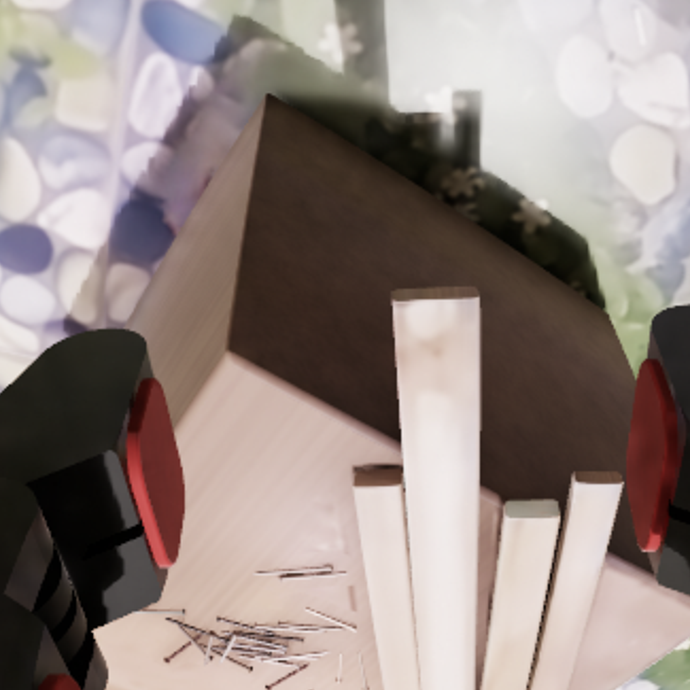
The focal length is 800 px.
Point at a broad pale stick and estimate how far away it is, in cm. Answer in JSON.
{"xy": [423, 336], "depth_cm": 22.3}
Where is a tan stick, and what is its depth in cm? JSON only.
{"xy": [506, 684], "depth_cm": 31.7}
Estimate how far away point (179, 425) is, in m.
0.253
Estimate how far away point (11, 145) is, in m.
0.449
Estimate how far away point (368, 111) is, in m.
0.442
